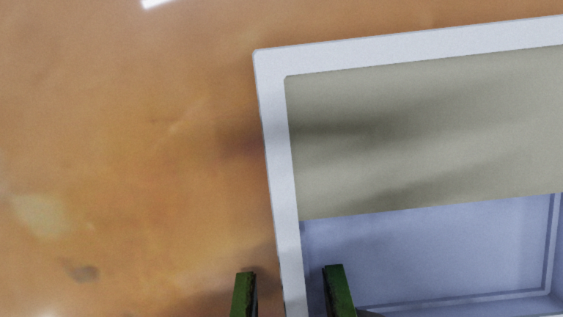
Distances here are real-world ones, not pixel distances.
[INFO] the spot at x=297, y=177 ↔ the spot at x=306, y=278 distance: 4.9 centimetres
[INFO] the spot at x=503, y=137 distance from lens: 12.3 centimetres
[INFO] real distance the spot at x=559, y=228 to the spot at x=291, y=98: 12.0 centimetres
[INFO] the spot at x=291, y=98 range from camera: 11.8 centimetres
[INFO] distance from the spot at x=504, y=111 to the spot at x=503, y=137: 0.9 centimetres
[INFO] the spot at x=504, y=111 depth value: 12.1 centimetres
